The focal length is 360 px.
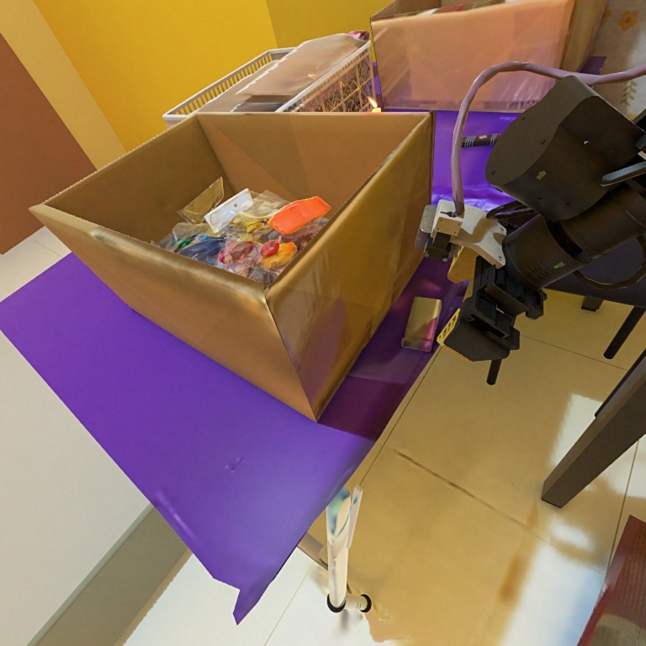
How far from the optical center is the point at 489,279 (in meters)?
0.310

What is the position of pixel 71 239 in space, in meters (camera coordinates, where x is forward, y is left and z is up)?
(0.434, 0.301, 0.100)

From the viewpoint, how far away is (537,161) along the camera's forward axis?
0.223 m

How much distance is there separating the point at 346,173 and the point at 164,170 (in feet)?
0.937

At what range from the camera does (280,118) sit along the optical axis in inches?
19.52

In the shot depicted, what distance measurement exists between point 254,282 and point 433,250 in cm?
16.5

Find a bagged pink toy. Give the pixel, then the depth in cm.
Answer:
(239, 252), 44.7 cm

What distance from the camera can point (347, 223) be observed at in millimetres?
313

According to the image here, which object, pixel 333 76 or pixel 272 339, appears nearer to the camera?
pixel 272 339

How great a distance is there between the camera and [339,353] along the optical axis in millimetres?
384

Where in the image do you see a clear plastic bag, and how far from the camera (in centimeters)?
[260, 209], 53.8 centimeters

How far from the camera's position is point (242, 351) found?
364mm

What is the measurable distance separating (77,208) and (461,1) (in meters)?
1.019

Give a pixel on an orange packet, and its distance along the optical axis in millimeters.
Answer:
[307, 218], 511 millimeters

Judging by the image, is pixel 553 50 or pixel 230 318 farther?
pixel 553 50

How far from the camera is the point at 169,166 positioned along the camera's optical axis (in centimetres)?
56.7

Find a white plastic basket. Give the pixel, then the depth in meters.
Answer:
(304, 72), 0.732 meters

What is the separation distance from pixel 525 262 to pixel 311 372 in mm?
211

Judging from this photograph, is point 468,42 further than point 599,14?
No

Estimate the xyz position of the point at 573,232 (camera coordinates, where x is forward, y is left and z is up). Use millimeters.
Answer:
(273, -189, 68)

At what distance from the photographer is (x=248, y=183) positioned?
633 mm
